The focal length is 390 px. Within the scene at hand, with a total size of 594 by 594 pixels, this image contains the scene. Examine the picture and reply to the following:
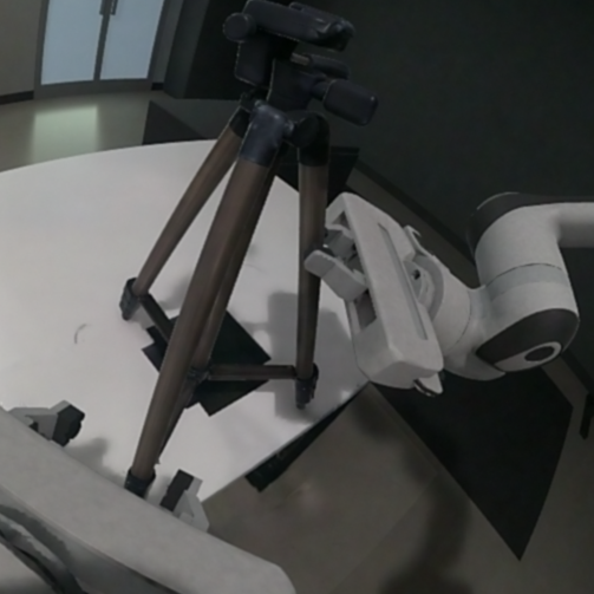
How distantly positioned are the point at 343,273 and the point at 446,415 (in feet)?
5.37

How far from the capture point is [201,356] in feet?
1.18

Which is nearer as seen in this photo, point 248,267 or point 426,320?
point 426,320

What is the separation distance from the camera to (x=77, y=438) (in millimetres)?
350

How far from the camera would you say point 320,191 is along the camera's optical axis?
261 mm

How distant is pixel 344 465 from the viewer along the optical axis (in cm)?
129.3

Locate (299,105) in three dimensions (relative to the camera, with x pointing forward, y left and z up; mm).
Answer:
(210, -4, 112)

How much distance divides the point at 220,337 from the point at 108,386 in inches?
6.83

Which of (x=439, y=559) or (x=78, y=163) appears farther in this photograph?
(x=439, y=559)

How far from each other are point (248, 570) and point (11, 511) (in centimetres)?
9.4

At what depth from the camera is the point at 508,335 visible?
0.32 meters

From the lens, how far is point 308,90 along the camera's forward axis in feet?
0.67

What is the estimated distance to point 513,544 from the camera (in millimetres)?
1275

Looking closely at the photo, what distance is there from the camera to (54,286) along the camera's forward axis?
48.5 centimetres

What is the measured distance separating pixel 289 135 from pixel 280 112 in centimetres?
1.4

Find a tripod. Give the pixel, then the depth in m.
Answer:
(286, 104), 0.208 m

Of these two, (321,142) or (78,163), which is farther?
(78,163)

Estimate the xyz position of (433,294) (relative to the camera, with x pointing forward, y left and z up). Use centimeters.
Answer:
(33.4, -12.2, 0.5)
